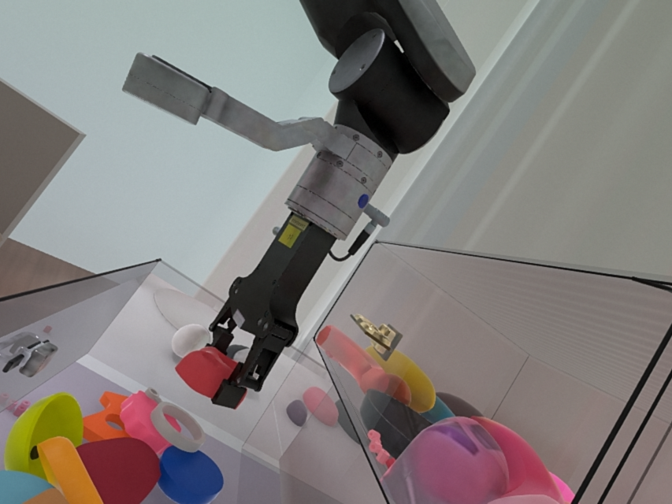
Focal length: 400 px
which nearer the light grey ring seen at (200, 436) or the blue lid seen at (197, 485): the blue lid
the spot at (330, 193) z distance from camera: 30 centimetres
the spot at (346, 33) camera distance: 32 centimetres
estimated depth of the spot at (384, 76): 29 centimetres
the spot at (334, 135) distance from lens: 30 centimetres
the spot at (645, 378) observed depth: 10 centimetres
